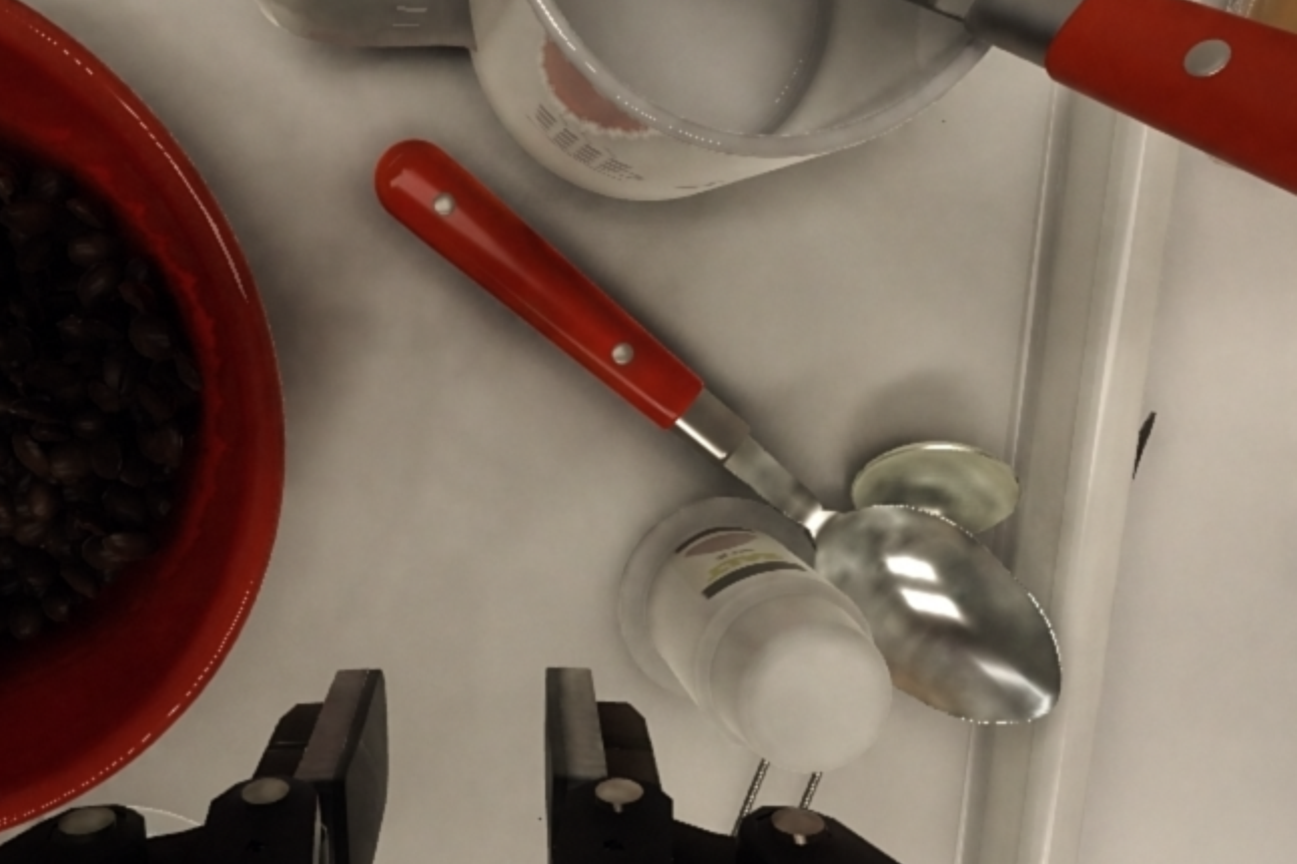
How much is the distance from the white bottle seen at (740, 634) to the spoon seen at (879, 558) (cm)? 7.4 cm
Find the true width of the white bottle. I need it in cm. 3.5 cm
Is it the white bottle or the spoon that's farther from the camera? the spoon
